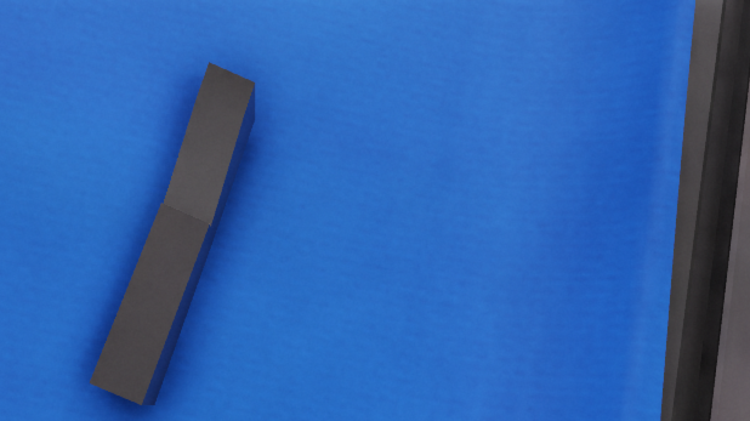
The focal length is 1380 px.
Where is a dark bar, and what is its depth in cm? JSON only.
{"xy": [185, 226], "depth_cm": 22.0}
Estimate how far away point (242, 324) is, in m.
0.22
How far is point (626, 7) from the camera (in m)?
0.23
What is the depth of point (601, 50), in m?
0.23
